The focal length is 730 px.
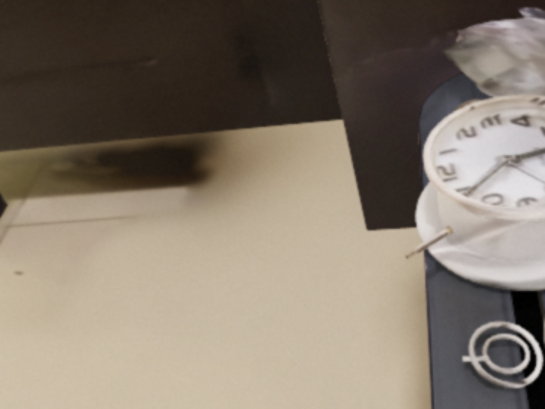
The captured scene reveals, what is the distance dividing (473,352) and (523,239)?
0.066 meters

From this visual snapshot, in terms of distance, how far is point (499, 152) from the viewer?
0.410 metres

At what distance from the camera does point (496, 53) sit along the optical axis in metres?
0.495

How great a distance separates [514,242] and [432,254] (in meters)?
0.050

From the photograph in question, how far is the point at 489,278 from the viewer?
0.389 meters

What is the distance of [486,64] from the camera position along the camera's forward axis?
0.494 m

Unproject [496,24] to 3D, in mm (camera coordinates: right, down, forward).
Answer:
(165, -130, 523)

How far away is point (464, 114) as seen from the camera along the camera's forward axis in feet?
1.409

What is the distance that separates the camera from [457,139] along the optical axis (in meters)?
0.427

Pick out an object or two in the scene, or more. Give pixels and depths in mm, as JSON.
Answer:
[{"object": "white round clock", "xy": [544, 222], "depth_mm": 368}]

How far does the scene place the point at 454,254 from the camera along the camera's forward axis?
1.328 ft

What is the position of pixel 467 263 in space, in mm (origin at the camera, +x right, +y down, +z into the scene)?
(109, 32, 398)

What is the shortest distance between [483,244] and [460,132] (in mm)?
76

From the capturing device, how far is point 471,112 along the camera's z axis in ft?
1.414
